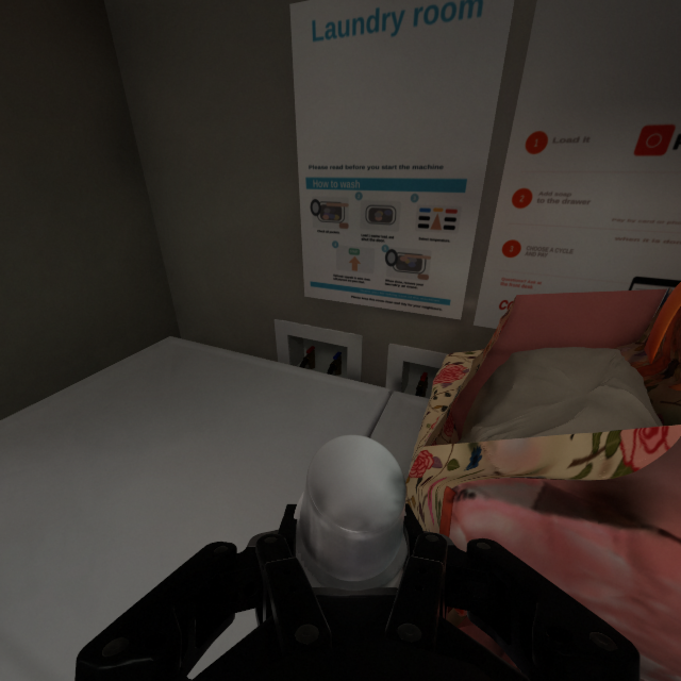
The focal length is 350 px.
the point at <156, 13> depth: 79 cm
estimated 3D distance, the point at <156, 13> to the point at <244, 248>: 54 cm
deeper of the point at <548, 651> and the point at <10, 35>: The point at <10, 35>
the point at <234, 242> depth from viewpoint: 97 cm
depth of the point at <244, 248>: 96 cm
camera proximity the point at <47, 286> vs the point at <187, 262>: The point at <47, 286>
